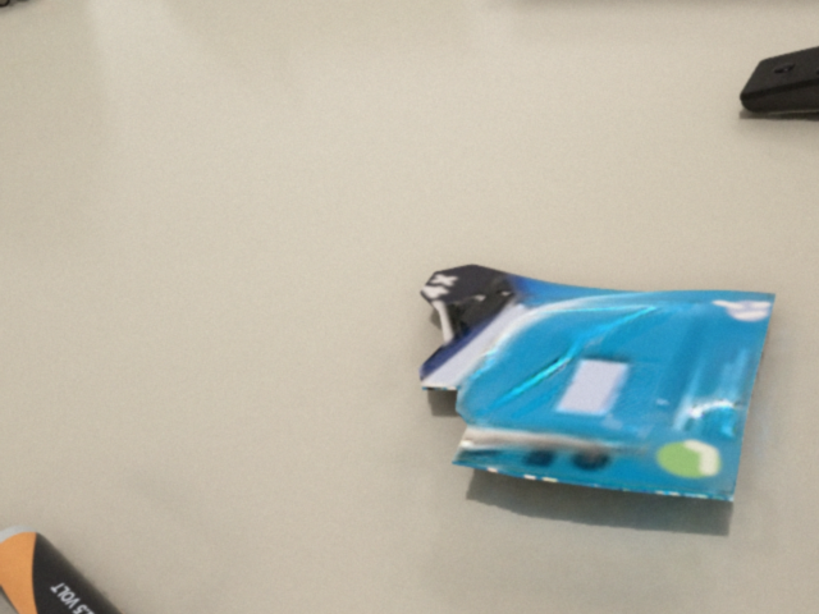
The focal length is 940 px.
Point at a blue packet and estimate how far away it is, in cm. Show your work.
Position in the image: (557, 365)
Opposite edges: (421, 365), (750, 397)
Span in pixels = √((750 - 421)² + (397 - 365)²) = 331 px
Physical span ≈ 7.9 cm
Depth = focal length · physical span / span in pixels = 940 · 7.9 / 331 = 22.4 cm
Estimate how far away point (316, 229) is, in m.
0.33
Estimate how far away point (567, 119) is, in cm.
37.0
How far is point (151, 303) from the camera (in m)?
0.30
